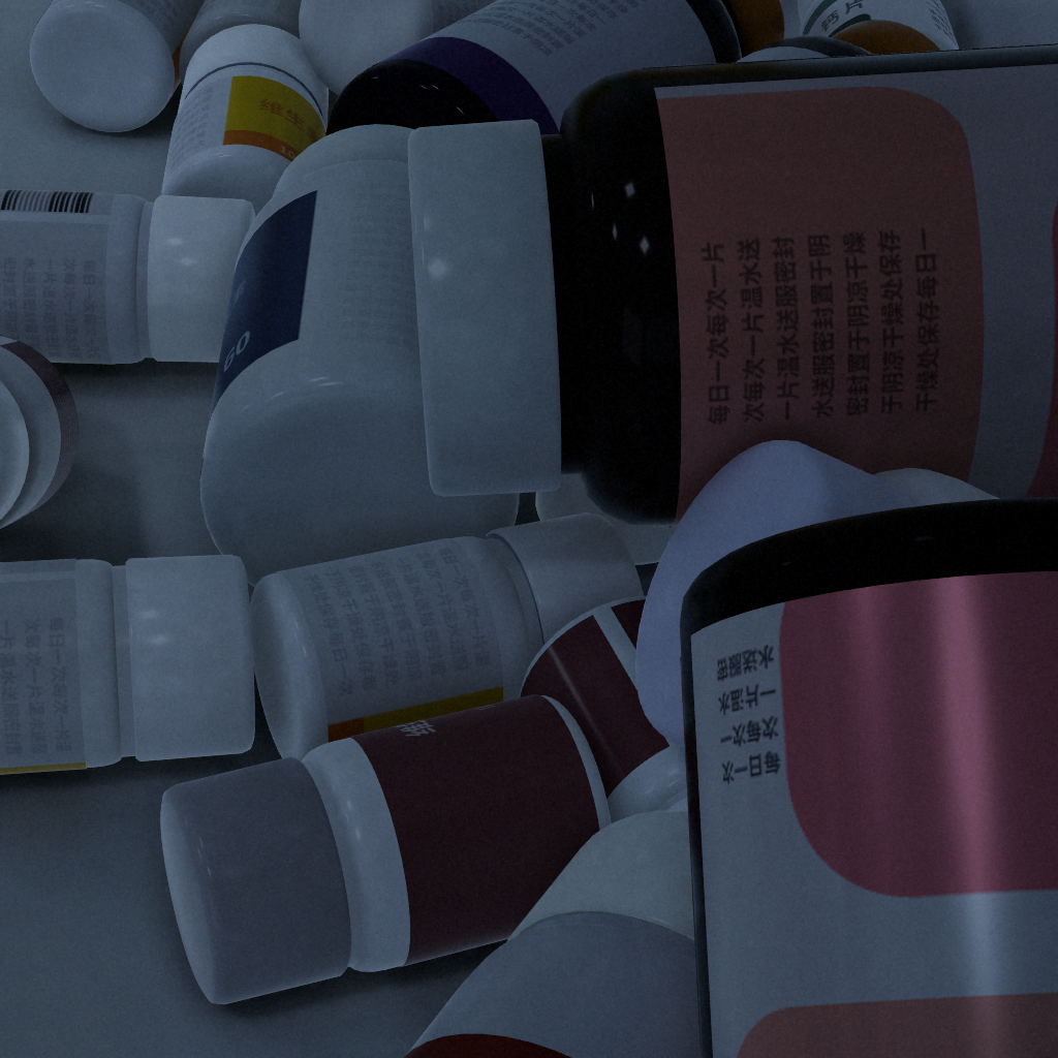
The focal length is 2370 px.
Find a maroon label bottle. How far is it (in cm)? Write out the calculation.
Location: (474, 786)
Opposite edges: (171, 898), (606, 798)
Apparent size = √((606 - 171)² + (898 - 798)²) = 446 px
Real size ≈ 5.8 cm
Distance from the camera = focal length · real size / apparent size = 2370 · 5.8 / 446 = 30.8 cm
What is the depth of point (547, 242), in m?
0.301
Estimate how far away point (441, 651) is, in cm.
33.5
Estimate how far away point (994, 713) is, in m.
0.215
